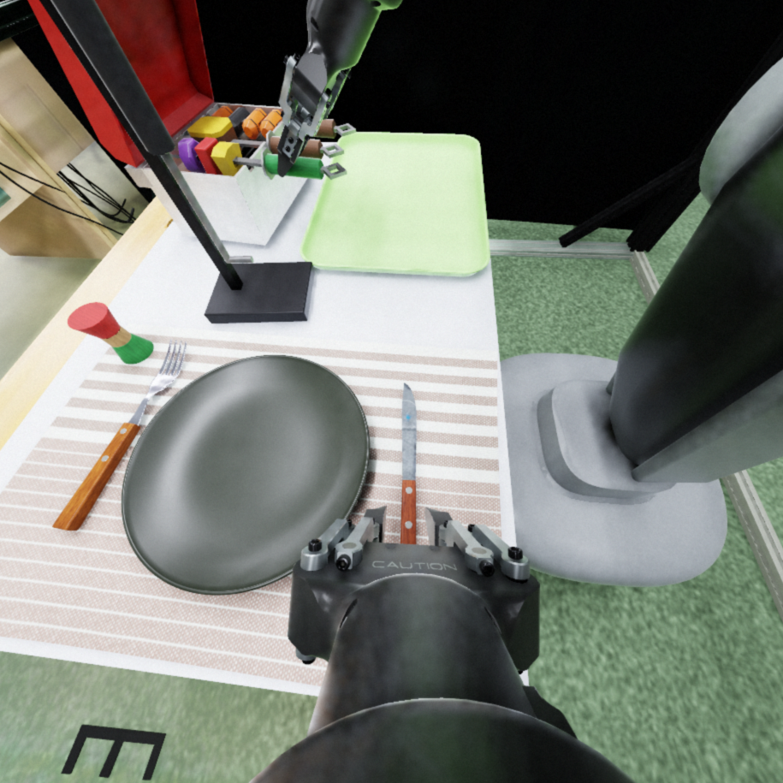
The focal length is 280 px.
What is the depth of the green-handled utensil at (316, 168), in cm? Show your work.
Actual size ≈ 6.6 cm
Opposite edges: (291, 166), (347, 172)
Size in the image = √((347 − 291)² + (172 − 166)²) = 56 px
Depth = focal length × actual size ÷ size in the image = 280 × 6.6 ÷ 56 = 33.0 cm
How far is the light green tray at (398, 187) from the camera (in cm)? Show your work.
Actual size ≈ 26.7 cm
Opposite edges: (317, 198), (485, 206)
Size in the image = √((485 − 317)² + (206 − 198)²) = 168 px
Depth = focal length × actual size ÷ size in the image = 280 × 26.7 ÷ 168 = 44.5 cm
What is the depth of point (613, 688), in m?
0.64
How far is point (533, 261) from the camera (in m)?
1.30
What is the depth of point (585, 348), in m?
1.07
